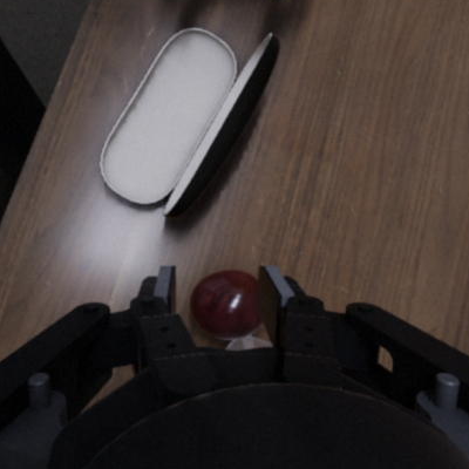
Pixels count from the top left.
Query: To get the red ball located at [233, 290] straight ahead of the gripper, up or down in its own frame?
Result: Down.
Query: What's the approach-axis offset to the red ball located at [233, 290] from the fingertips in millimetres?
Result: Approx. 127 mm.
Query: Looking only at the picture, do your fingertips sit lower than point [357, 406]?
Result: No.
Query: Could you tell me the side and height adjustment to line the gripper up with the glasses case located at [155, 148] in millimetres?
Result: Left 41 mm, then up 48 mm.
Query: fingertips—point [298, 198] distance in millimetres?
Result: Approx. 222 mm.
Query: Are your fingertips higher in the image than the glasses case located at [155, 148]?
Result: No.
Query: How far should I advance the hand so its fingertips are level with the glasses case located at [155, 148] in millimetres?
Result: Approx. 206 mm.
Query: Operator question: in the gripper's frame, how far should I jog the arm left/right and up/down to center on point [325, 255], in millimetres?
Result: Right 109 mm, then down 44 mm.
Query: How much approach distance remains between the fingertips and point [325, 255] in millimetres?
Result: Approx. 188 mm.
